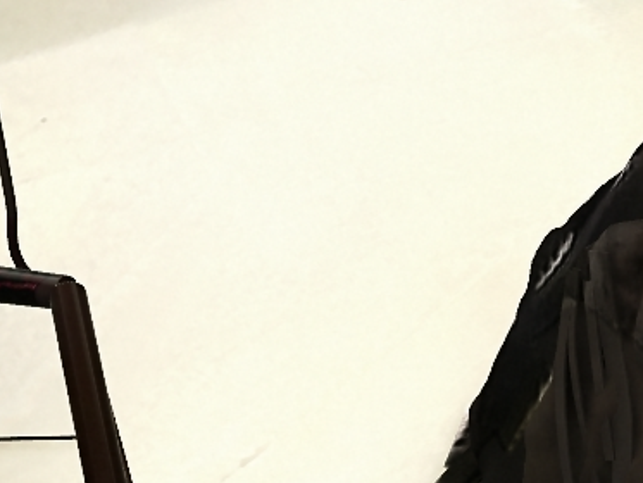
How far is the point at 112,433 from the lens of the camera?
2.336ft

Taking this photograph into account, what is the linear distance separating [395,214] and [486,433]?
45.8 cm

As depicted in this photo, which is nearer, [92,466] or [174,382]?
[92,466]

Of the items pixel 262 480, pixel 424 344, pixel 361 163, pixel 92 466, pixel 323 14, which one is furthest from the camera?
pixel 323 14

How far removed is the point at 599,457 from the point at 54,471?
0.629 metres

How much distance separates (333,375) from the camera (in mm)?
1998

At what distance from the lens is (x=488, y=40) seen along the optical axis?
8.308 feet

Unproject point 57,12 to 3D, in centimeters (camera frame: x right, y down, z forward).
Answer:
(-38.2, -33.1, 261.2)

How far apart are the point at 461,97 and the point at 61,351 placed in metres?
1.724

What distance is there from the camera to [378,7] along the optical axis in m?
2.607

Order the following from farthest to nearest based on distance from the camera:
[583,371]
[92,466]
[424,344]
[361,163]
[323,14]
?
[323,14] → [361,163] → [424,344] → [583,371] → [92,466]

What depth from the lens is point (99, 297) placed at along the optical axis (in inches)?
82.88

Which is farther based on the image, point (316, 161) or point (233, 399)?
point (316, 161)

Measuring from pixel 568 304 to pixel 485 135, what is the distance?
0.860 meters

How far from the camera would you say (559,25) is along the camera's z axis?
8.403 ft

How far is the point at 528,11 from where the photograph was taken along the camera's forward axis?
2592 mm

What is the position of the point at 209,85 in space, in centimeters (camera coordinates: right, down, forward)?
(-15.1, -21.1, 245.4)

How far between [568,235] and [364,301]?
14.75 inches

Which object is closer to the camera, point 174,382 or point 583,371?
point 583,371

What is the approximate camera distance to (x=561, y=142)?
7.668ft

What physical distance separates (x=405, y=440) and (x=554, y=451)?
350mm

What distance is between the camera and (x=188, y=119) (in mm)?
2390

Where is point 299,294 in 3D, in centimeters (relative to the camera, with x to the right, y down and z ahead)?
(-2.6, 6.1, 210.6)
